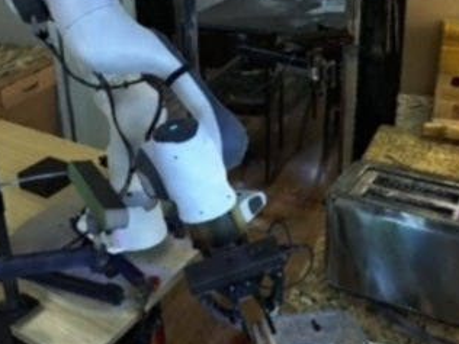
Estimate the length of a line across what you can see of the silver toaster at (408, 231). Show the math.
True size ≈ 25.0 cm
Endpoints: (393, 308), (421, 169)
Size in pixels = sqrt((421 - 393)^2 + (308 - 169)^2) = 142 px
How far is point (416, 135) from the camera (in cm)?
167.8
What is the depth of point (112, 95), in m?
1.242
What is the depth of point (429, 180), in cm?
108.2
